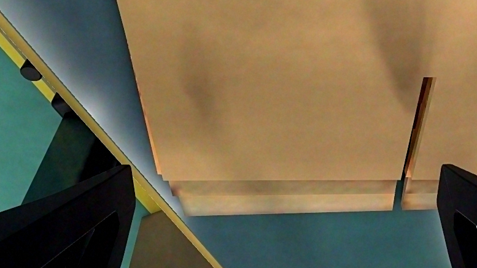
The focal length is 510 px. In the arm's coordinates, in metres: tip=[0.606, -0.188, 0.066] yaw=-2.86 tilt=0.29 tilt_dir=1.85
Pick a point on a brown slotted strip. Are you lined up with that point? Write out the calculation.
Brown slotted strip: pixel (329, 17)
Spot straight below the gripper: (286, 126)
Error right in the picture ~ 0.012 m
Error up in the picture ~ 0.044 m
Picture right, in the arm's axes = (cos(yaw), sin(yaw)) = (cos(-2.86), sin(-2.86)) = (-0.961, -0.278)
Picture up, in the arm's axes = (-sin(yaw), cos(yaw)) = (0.278, -0.961)
Move = error right * picture right + error up * picture up = 0.012 * (-0.961, -0.278) + 0.044 * (0.278, -0.961) = (0.001, -0.046) m
Target = tip + move = (0.606, -0.188) + (0.001, -0.046) = (0.607, -0.234) m
Length of the move = sqrt(0.001**2 + (-0.046)**2) = 0.046 m
Lined up (within 0.02 m)? 0.046 >= 0.02, so no
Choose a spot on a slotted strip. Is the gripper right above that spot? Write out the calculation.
Slotted strip: pixel (420, 118)
Spot straight below the gripper: (286, 126)
Error right in the picture ~ 0.045 m
Error up in the picture ~ 0.001 m
Picture right, in the arm's axes = (cos(yaw), sin(yaw)) = (cos(-2.86), sin(-2.86)) = (-0.961, -0.278)
Picture up, in the arm's axes = (-sin(yaw), cos(yaw)) = (0.278, -0.961)
Move = error right * picture right + error up * picture up = 0.045 * (-0.961, -0.278) + 0.001 * (0.278, -0.961) = (-0.043, -0.013) m
Target = tip + move = (0.606, -0.188) + (-0.043, -0.013) = (0.563, -0.201) m
Length of the move = sqrt((-0.043)**2 + (-0.013)**2) = 0.045 m
Lined up (within 0.02 m)? 0.045 >= 0.02, so no
